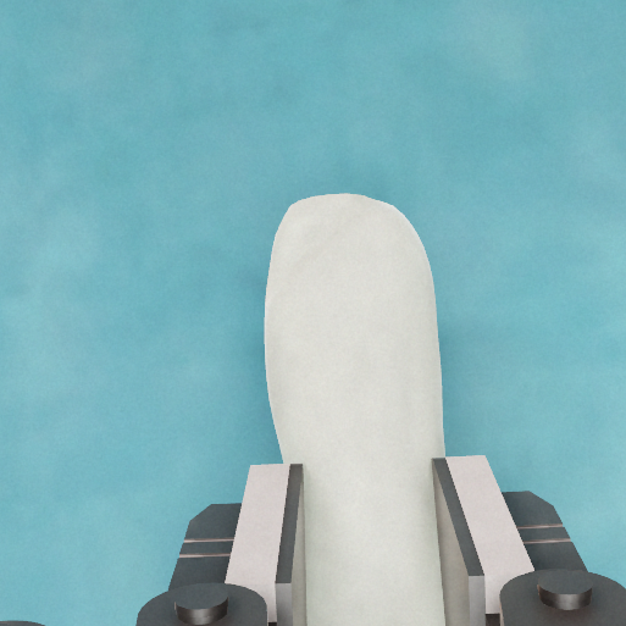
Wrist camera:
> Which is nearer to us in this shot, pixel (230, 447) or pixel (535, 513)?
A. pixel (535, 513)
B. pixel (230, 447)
A. pixel (535, 513)
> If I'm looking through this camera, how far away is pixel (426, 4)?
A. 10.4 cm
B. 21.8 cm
B. 21.8 cm
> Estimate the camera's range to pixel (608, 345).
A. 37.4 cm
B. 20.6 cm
B. 20.6 cm
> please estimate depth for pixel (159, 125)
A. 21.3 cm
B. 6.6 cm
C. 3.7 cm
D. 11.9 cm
A. 21.3 cm
